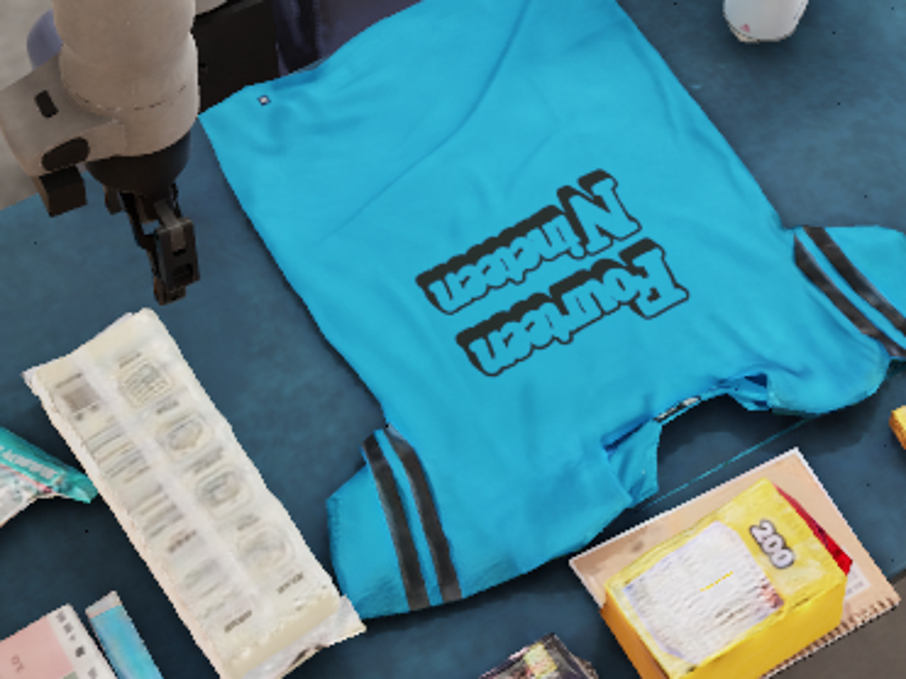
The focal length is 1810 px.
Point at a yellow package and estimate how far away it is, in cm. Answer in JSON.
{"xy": [687, 602], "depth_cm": 134.9}
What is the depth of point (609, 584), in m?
1.36
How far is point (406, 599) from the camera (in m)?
1.42
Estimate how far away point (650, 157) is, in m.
1.69
